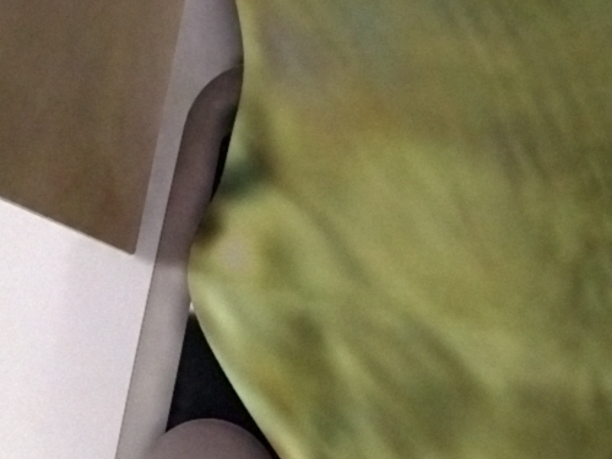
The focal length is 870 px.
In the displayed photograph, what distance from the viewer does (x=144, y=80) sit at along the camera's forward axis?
0.486ft

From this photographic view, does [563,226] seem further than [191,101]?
No

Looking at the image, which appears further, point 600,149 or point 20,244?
point 20,244

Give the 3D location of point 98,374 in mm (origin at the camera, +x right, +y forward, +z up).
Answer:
(-37, 156, -26)

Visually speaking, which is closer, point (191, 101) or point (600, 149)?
point (600, 149)

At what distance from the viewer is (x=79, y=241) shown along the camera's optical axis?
16.0 cm

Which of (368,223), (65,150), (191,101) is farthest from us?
(191,101)

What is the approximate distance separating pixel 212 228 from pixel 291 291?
0.057 feet

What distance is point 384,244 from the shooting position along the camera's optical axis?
5.47 inches

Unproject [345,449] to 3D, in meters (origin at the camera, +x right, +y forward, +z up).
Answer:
(0.006, 0.142, -0.036)

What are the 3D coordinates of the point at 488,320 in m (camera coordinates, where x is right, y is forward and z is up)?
(0.028, 0.130, -0.014)

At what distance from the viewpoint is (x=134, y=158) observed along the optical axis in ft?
0.490

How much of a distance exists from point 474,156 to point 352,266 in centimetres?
2.7

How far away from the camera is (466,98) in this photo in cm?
14.0

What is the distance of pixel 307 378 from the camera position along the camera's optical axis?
144 mm

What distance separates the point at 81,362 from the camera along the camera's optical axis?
156 millimetres

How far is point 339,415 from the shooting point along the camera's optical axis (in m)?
0.143

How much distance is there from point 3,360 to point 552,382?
0.312ft

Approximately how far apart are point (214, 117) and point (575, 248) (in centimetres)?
6.7

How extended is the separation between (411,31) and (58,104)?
61 mm

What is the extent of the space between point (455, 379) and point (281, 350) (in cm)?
3.0

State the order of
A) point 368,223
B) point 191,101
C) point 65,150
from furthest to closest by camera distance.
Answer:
point 191,101, point 368,223, point 65,150

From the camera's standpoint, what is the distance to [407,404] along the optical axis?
0.450 feet
